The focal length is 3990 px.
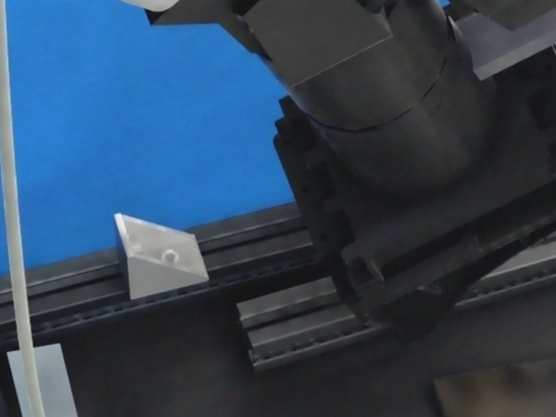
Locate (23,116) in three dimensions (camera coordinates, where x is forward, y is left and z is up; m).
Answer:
(1.485, 0.095, 0.034)

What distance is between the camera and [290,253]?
143.4 cm

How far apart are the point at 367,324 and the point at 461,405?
7.0cm

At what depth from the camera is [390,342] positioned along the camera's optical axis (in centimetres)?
143.8

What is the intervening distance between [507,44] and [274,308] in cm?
16.4

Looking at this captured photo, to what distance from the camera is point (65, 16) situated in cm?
150.9

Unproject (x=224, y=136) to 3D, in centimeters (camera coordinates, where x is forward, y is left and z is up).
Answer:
(147.7, 2.0, 2.7)

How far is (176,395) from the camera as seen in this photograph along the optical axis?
4.684 feet

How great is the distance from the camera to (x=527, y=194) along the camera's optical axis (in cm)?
134.6

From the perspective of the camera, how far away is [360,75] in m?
1.25

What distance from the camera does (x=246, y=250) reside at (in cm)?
143.2

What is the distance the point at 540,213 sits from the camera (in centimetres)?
134.1

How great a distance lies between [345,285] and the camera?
1348 mm

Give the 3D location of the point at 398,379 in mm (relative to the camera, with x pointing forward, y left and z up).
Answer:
(1430, -43, -61)
